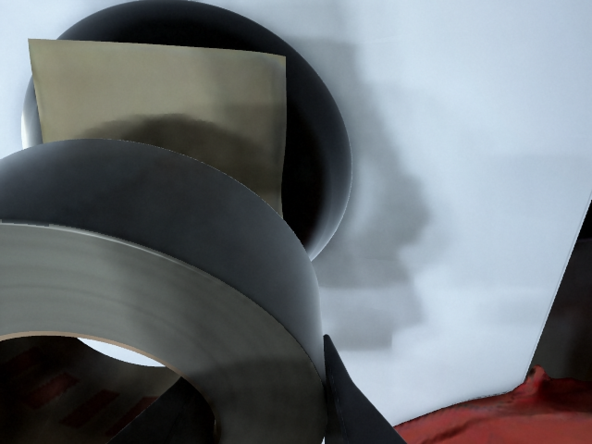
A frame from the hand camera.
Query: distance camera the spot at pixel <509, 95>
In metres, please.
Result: I'd say 0.223 metres.
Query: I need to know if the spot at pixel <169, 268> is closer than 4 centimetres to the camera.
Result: no
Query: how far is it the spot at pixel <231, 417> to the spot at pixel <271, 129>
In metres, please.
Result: It comes to 0.112 metres.
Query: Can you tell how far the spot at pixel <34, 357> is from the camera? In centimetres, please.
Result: I'd say 14.8 centimetres.
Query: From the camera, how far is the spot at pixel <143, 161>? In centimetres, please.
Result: I'd say 11.1 centimetres.
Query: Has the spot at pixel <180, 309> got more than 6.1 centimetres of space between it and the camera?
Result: yes
